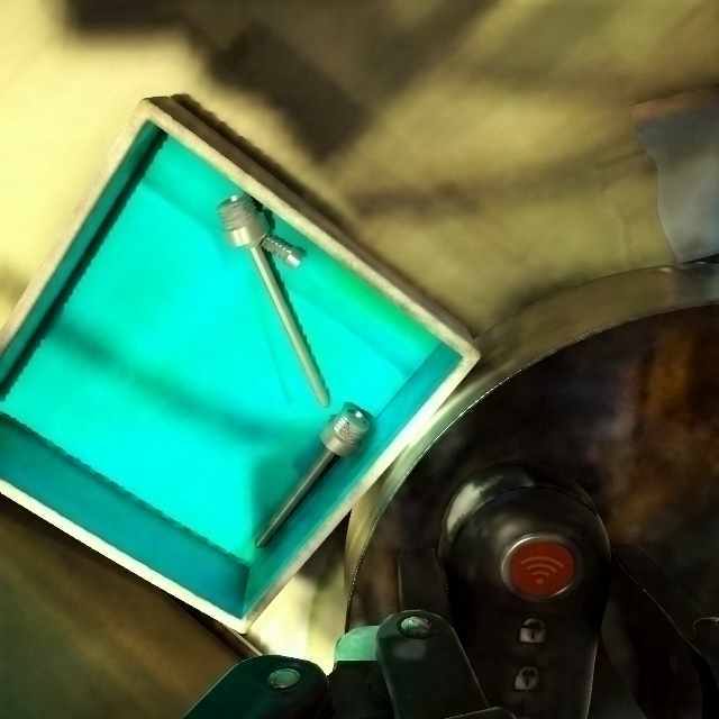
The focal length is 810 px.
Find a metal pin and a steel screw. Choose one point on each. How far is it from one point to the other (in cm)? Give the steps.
Metal pin: pixel (254, 228), depth ≈ 13.7 cm
Steel screw: pixel (269, 243), depth ≈ 14.2 cm
Offset in the image plane ≈ 0.3 cm
Depth offset = 14.2 - 13.7 = 0.5 cm
Straight-line distance = √(offset in the image plane² + depth offset²) = √(0.3² + 0.5²) = 0.6 cm
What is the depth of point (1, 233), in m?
0.146
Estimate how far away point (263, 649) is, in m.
0.181
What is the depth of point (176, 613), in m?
0.169
